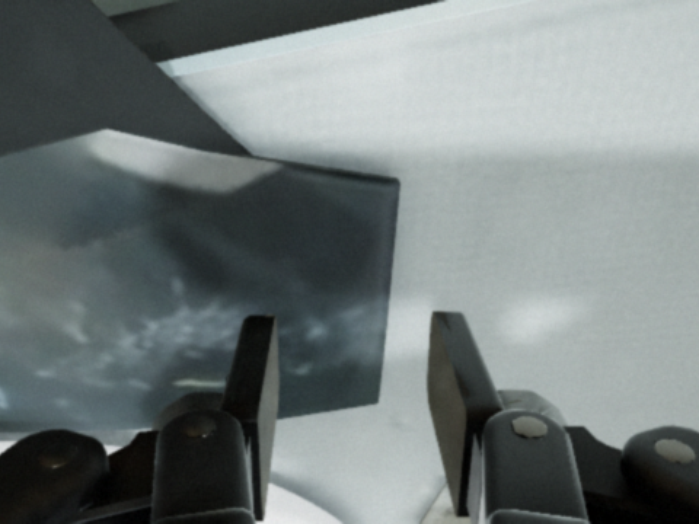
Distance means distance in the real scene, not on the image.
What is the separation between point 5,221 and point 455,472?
10.0cm

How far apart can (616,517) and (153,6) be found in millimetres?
158

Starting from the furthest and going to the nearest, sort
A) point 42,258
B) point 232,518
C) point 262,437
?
point 42,258 → point 262,437 → point 232,518

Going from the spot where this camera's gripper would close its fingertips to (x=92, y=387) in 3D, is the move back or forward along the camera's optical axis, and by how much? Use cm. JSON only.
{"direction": "forward", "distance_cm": 2.4}

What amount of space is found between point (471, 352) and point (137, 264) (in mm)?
72

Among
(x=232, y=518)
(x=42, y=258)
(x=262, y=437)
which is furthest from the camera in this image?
(x=42, y=258)

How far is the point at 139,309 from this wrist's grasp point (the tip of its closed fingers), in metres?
0.049

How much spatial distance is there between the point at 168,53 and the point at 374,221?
0.193ft

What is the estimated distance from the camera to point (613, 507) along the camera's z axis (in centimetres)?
9.0

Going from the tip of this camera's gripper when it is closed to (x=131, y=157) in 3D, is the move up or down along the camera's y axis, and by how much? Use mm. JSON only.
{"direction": "up", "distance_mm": 39}

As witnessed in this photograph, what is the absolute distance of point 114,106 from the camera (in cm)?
11.8

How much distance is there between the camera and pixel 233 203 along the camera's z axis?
0.432 feet

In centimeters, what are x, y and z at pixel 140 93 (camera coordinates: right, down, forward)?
(-3.7, -3.0, 11.7)

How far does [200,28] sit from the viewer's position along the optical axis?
15.3 centimetres

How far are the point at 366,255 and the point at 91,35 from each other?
0.229ft

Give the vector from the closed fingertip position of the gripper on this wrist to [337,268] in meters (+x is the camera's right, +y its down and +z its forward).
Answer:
(-0.003, -0.018, 0.005)

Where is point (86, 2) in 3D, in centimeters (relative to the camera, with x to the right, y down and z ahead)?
(-4.3, -4.2, 10.6)

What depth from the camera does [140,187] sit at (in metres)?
0.128

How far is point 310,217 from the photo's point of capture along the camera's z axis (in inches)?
5.41

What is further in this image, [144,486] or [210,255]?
[210,255]

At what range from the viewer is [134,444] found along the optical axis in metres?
0.100

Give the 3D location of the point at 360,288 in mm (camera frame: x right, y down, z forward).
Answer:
(2, 6, 153)

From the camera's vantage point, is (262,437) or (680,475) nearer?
(680,475)

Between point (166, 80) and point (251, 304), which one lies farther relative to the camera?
point (251, 304)

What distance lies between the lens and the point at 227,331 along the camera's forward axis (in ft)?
0.505

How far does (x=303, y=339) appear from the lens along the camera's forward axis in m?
0.161
